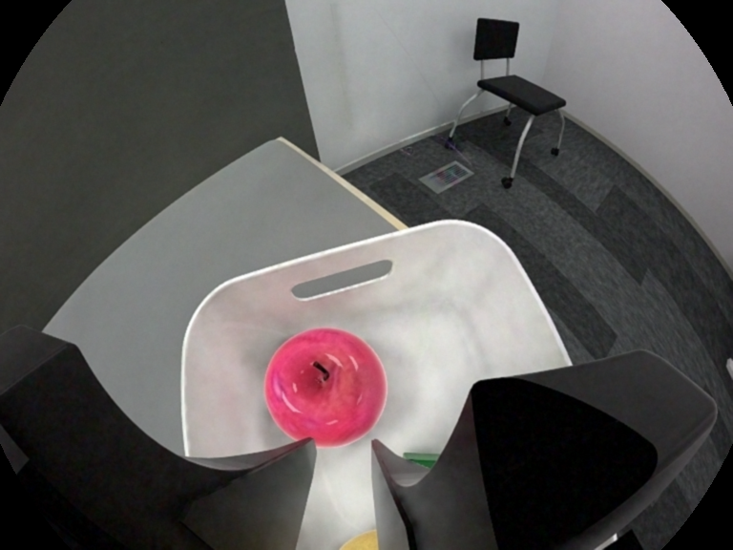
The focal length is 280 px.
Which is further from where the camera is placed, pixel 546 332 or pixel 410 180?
pixel 410 180

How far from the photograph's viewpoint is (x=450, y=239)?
0.178 metres

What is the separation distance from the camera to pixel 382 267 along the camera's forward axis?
10.51 inches

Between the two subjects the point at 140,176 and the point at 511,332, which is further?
the point at 140,176

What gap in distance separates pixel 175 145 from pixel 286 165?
0.285 meters

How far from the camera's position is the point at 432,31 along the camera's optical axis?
1063mm

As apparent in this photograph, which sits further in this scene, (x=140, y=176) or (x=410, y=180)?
(x=410, y=180)

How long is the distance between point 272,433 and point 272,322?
0.298 ft

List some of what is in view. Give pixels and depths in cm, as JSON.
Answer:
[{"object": "office chair", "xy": [529, 95], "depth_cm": 112.8}, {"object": "red apple", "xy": [328, 376], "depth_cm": 15.4}]

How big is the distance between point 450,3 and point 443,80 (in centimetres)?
52.0

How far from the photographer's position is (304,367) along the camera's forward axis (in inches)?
6.11

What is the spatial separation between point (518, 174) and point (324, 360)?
5.786ft

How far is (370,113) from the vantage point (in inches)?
51.81

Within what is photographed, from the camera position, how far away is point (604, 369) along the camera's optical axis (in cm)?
1.3

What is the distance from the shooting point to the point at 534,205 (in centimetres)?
132.8

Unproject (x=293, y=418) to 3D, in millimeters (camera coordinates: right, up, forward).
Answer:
(-41, -80, 137)

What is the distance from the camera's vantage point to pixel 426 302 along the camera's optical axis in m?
0.236

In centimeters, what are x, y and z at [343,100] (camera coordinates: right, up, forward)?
(-11.4, 84.8, 116.8)
